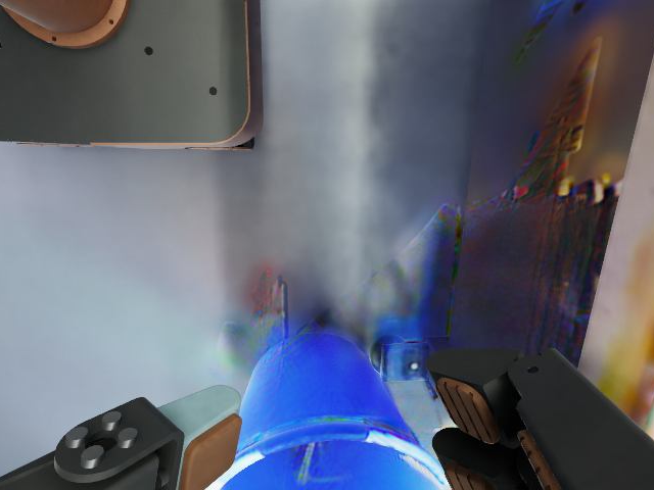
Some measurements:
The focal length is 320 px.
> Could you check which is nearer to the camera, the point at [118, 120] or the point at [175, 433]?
The point at [175, 433]
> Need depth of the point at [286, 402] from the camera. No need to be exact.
Approx. 0.64 m
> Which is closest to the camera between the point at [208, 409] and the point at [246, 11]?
The point at [208, 409]
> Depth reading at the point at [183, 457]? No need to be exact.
Approx. 0.08 m
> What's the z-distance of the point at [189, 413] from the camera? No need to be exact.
Approx. 0.09 m
